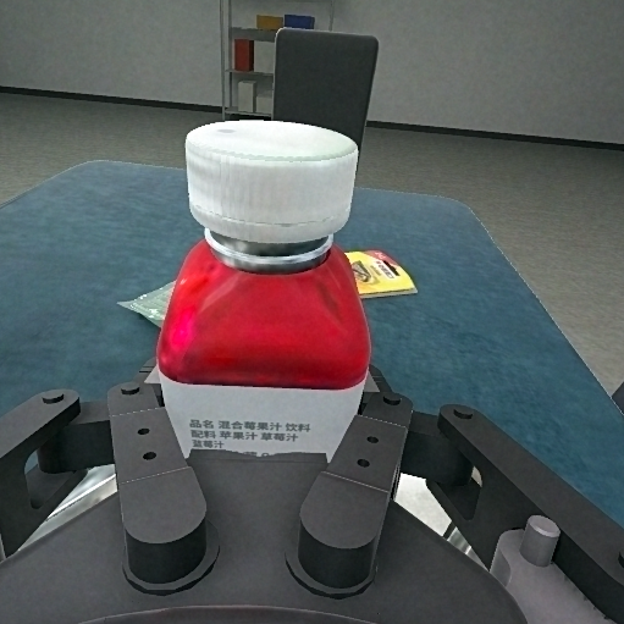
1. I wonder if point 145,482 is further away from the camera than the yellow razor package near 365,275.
no
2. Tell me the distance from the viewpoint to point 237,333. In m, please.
about 0.094 metres
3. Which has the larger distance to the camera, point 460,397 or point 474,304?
point 474,304
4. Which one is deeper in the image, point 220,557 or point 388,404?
point 388,404
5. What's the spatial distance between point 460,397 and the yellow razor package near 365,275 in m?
about 0.177 metres
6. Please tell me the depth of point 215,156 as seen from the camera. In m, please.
about 0.080 metres
